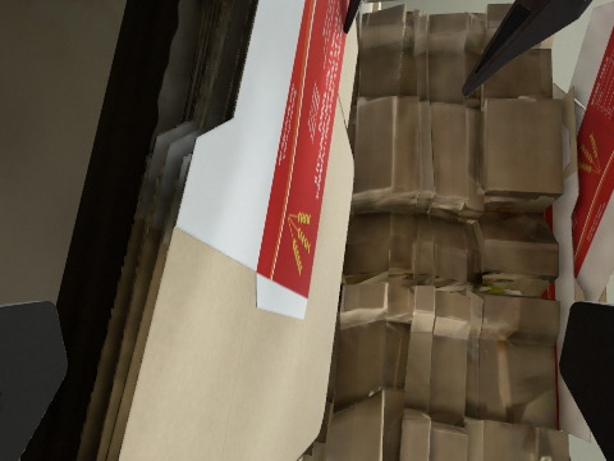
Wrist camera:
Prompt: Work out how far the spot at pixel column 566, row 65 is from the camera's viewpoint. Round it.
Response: 157 centimeters

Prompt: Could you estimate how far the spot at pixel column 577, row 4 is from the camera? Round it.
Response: 21 centimeters

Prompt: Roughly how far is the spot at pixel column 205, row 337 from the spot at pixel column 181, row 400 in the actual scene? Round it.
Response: 2 centimeters

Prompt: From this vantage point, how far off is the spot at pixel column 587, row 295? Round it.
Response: 34 centimeters

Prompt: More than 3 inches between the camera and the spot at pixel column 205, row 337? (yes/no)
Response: yes

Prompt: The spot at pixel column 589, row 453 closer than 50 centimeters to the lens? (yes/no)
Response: no

